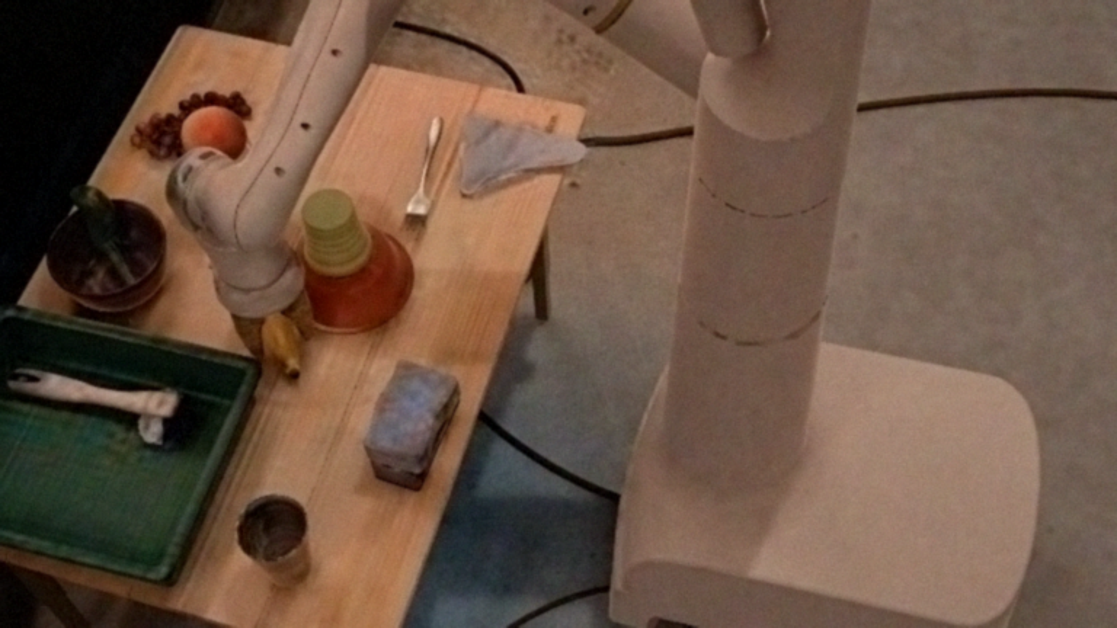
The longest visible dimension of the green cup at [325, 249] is 0.1 m.
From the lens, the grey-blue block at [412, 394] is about 1.6 m away.
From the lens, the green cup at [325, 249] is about 1.7 m away.
